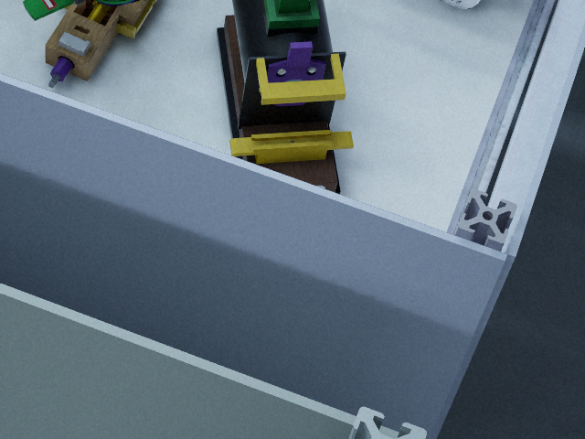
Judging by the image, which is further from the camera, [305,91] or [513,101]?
[513,101]

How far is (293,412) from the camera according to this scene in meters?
1.122

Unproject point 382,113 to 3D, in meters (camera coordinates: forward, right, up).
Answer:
(2.312, 0.108, 0.126)

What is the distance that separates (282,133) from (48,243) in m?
0.857

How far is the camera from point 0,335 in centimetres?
117.5

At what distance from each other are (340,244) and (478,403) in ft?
5.900

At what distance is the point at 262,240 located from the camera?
1.251 meters

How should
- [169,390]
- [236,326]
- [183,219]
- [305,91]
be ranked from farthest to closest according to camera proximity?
[305,91], [236,326], [183,219], [169,390]

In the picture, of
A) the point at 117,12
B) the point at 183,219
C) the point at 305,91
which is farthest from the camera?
the point at 117,12

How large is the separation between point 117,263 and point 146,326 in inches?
3.28

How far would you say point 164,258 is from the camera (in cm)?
131.7

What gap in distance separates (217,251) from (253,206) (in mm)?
76

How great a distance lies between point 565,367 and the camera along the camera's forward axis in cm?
302.8

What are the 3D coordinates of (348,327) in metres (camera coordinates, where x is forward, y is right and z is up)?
(1.311, 0.038, -0.073)

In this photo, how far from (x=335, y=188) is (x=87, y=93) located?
1.044 ft

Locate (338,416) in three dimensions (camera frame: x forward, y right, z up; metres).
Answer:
(1.110, 0.026, -0.113)

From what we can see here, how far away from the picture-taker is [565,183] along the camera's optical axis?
319.3 centimetres

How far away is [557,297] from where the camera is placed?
3087 mm

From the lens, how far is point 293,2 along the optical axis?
210.9 cm

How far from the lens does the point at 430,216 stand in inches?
88.61

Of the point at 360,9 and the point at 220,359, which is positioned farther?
the point at 360,9

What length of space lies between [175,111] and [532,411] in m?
0.965

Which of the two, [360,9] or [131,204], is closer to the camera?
[131,204]
